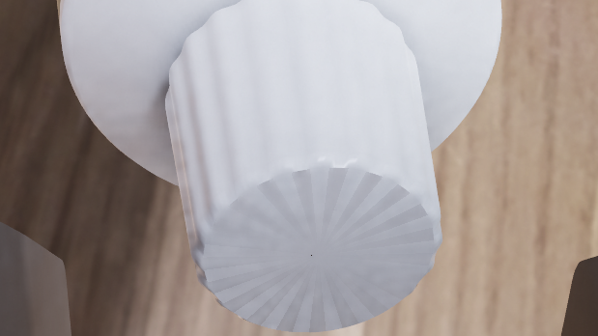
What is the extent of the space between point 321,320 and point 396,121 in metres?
0.014

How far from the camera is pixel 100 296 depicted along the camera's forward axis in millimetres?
233

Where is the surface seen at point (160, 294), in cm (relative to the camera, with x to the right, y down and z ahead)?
(-2.6, 2.4, 23.7)

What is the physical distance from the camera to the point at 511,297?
0.256m

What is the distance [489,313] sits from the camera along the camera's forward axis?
252mm

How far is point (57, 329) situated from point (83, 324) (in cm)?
14.9

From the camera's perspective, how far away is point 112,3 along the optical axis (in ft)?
0.282

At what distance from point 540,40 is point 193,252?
9.10 inches

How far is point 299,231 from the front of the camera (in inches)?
2.94

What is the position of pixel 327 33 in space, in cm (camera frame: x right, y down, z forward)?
(0.2, -0.8, 7.9)

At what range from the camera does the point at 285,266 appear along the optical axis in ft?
0.251

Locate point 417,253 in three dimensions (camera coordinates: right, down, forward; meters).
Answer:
(0.007, 0.005, 0.077)

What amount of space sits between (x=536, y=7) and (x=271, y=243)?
237mm

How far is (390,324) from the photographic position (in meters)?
0.245

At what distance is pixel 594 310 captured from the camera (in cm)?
8.5
